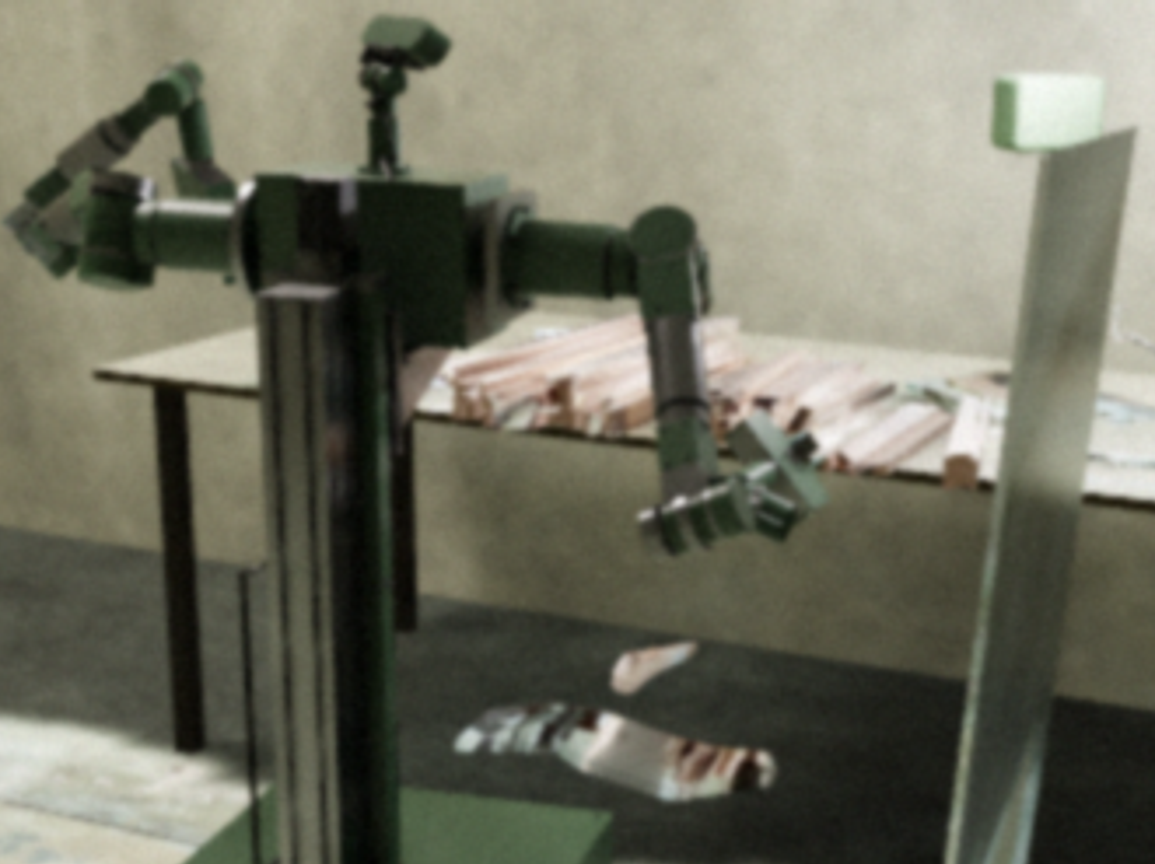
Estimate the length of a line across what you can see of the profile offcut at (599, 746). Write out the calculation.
Actual size ≈ 50.1 cm
Edges: (479, 718), (768, 787)
Size in pixels = √((768 - 479)² + (787 - 718)²) = 297 px
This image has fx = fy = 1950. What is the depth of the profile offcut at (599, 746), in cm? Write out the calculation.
Depth = focal length · actual size / size in pixels = 1950 · 50.1 / 297 = 328.9 cm
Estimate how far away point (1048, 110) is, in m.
3.118
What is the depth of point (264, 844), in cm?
268.6
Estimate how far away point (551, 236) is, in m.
2.384
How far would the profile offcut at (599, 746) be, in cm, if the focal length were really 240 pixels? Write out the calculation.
Depth = focal length · actual size / size in pixels = 240 · 50.1 / 297 = 40.5 cm
